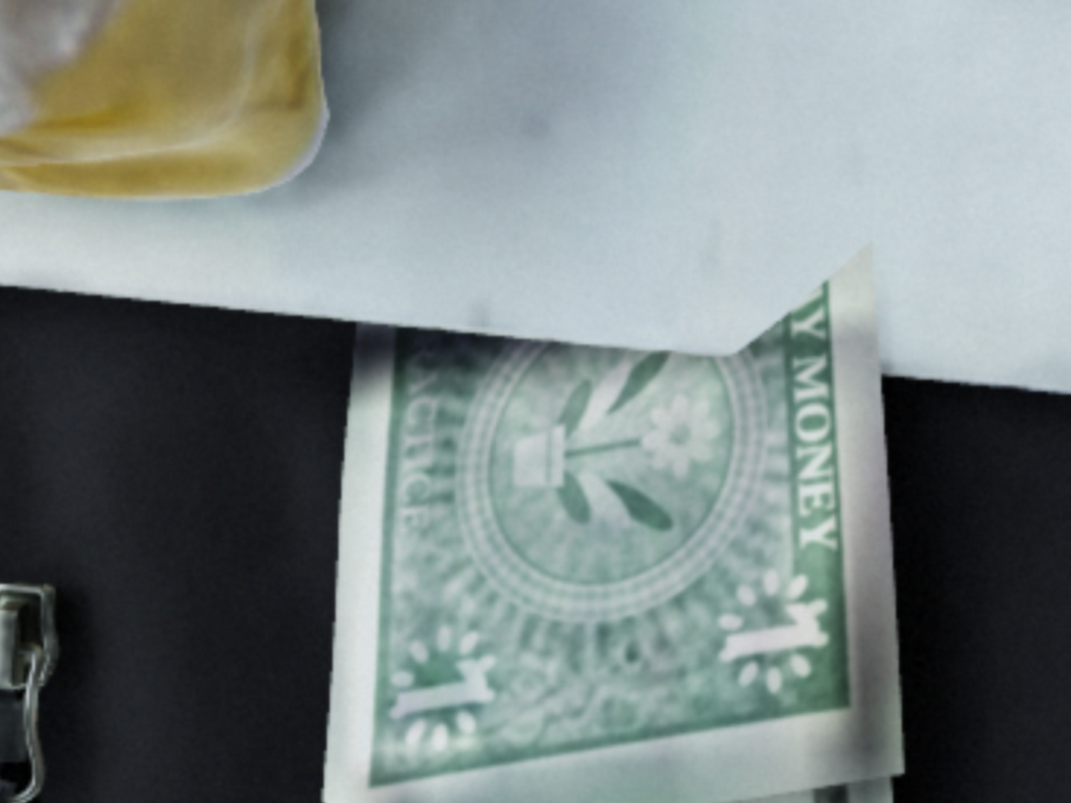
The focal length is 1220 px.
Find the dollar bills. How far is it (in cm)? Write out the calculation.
Pixel: (669, 769)
Edge pixels: (329, 717), (898, 678)
Size in pixels = √((898 - 329)² + (717 - 678)²) = 570 px
Real size ≈ 6.9 cm
Depth = focal length × real size / size in pixels = 1220 × 6.9 / 570 = 14.8 cm
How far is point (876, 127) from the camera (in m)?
0.15
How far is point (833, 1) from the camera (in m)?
0.15
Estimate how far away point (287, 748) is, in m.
0.17
